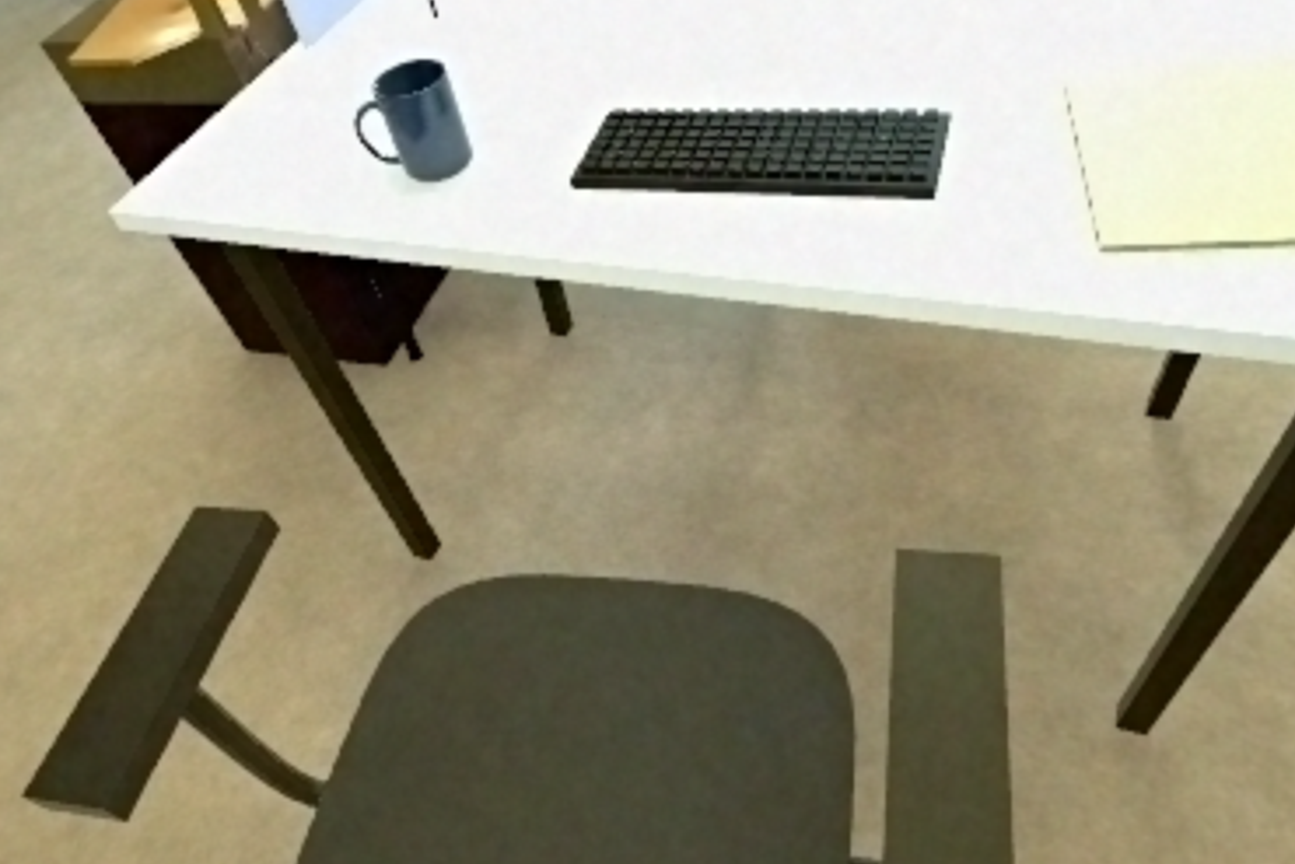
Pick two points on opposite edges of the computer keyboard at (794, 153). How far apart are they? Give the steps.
Real size ≈ 35.1 cm
Endpoints: (585, 153), (944, 153)
Apparent size = 944 - 585 = 359 px
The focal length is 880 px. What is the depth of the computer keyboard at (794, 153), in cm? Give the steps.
Distance from the camera = focal length * real size / apparent size = 880 * 35.1 / 359 = 86.0 cm
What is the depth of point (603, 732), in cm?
81.2
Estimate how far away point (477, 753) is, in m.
0.820
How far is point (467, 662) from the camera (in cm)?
88.0
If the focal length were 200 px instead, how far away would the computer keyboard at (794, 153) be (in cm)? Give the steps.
Distance from the camera = focal length * real size / apparent size = 200 * 35.1 / 359 = 19.6 cm
